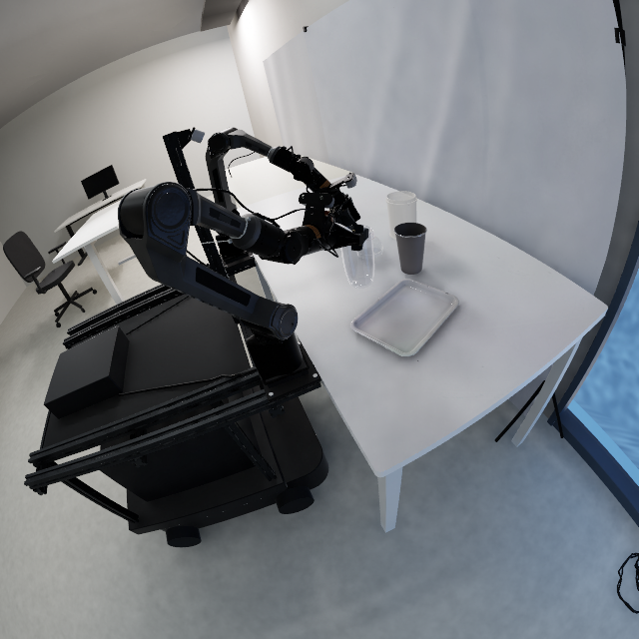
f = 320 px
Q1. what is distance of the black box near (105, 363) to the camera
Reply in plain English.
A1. Close to 71 centimeters.

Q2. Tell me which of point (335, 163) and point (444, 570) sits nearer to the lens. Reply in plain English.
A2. Point (444, 570) is closest.

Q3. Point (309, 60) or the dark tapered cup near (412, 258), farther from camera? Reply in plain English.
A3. The more distant is point (309, 60).

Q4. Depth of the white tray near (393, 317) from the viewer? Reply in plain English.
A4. Looks like 73 centimeters.

